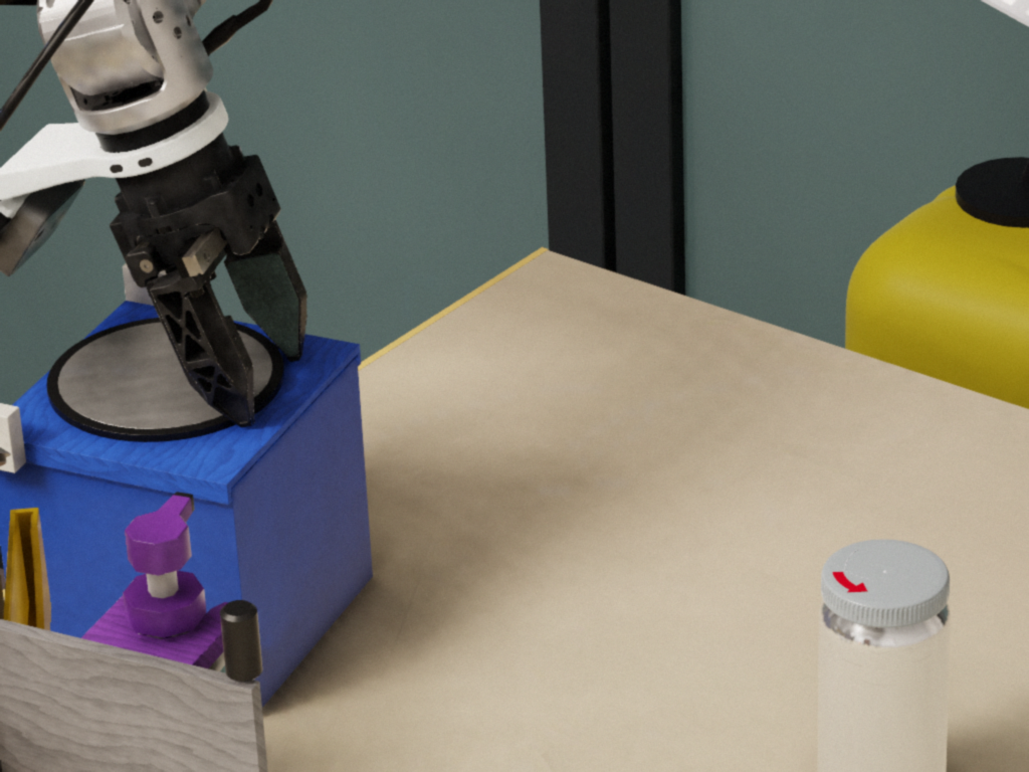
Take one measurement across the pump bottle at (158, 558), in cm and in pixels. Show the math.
Physical span ≈ 4.5 cm
Opposite edges: (153, 511), (168, 637)
Apparent span = sqrt((168 - 153)^2 + (637 - 511)^2) = 127 px
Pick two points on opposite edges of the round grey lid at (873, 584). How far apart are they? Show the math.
Physical span ≈ 5.1 cm
Opposite edges: (821, 584), (949, 584)
Apparent span = 949 - 821 = 128 px
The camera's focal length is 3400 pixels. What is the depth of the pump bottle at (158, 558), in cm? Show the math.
Distance = focal length * physical span / apparent span = 3400 * 4.5 / 127 = 120.5 cm
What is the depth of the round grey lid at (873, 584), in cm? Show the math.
Distance = focal length * physical span / apparent span = 3400 * 5.1 / 128 = 135.5 cm
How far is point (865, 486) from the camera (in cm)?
162.9
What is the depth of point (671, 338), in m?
1.761
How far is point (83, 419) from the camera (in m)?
1.462
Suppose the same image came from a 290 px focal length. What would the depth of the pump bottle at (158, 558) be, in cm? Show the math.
Distance = focal length * physical span / apparent span = 290 * 4.5 / 127 = 10.3 cm
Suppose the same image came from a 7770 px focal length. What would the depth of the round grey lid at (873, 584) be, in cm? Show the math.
Distance = focal length * physical span / apparent span = 7770 * 5.1 / 128 = 309.6 cm
